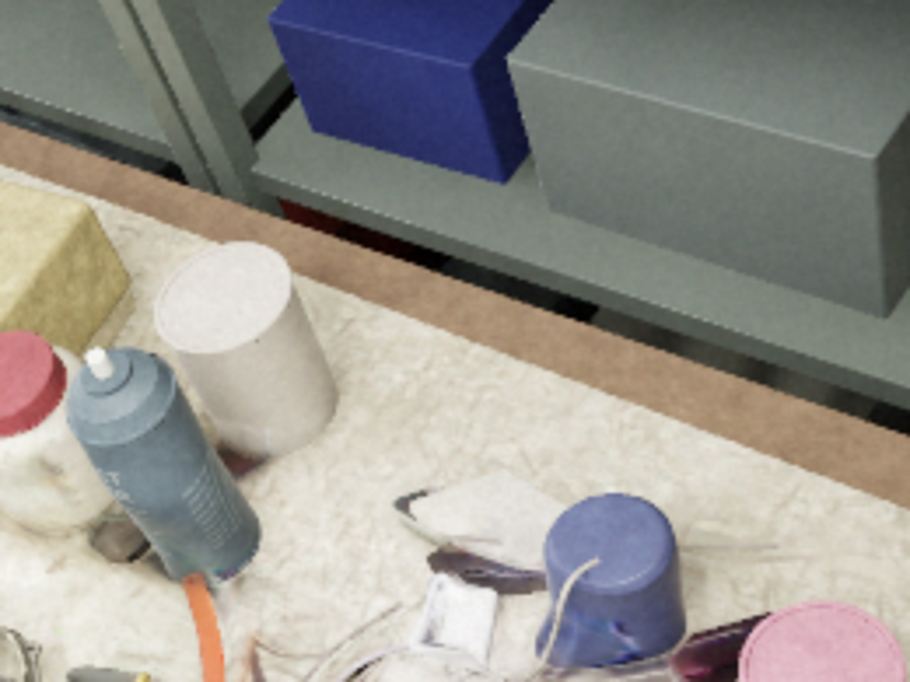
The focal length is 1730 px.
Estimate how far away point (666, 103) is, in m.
1.10
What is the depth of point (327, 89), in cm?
134.9
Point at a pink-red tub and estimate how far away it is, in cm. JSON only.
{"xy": [831, 673], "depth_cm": 88.5}
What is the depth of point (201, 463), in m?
1.05
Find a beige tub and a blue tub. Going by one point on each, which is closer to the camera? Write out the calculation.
Beige tub: at (257, 347), depth: about 109.4 cm
Blue tub: at (645, 550), depth: about 94.5 cm
Comparison: 94.5 < 109.4
Closer: blue tub
